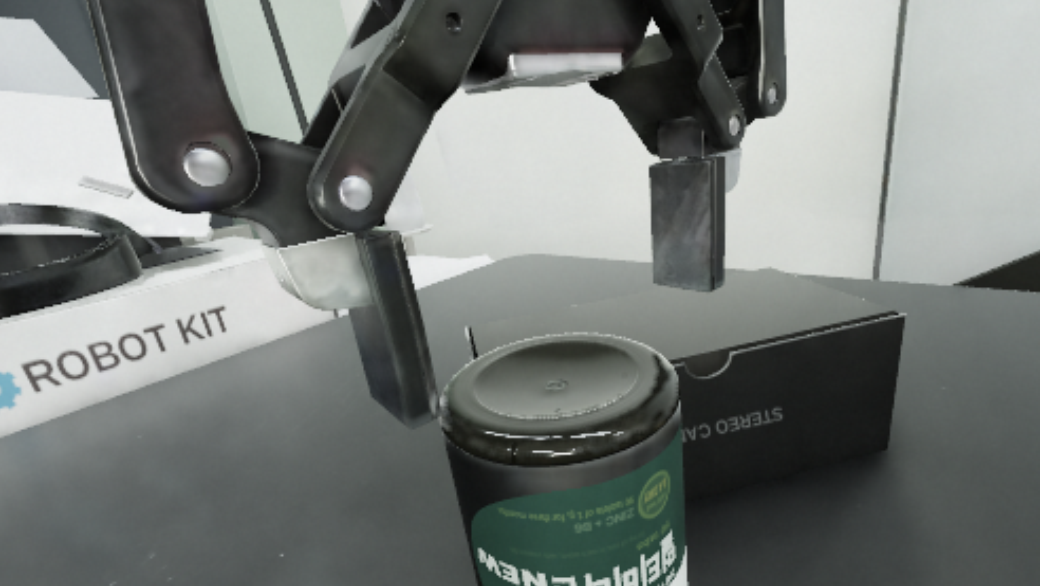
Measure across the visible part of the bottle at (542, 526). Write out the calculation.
Actual size ≈ 5.6 cm
Edge pixels: (465, 530), (684, 520)
Size in pixels = √((684 − 465)² + (530 − 520)²) = 219 px
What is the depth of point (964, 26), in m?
1.01
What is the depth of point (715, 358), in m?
0.23
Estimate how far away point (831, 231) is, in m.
1.27
